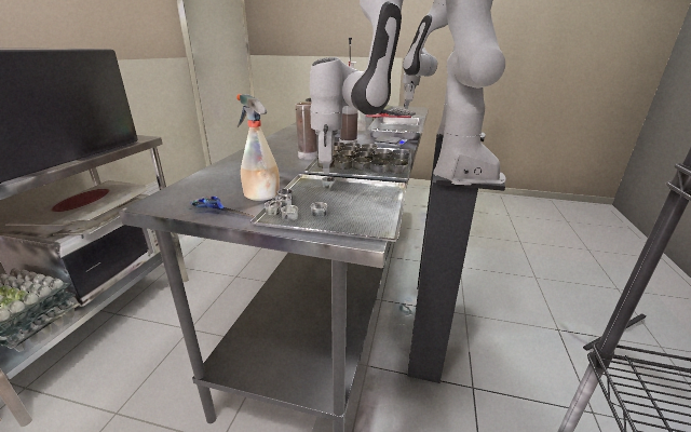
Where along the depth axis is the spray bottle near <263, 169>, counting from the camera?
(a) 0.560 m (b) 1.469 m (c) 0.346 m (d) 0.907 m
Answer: d
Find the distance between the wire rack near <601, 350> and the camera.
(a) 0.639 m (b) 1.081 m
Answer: a
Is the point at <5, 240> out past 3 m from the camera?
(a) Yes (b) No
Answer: b
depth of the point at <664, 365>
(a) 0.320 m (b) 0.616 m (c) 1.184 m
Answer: b
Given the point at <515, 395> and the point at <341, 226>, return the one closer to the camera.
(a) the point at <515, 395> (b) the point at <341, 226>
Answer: b
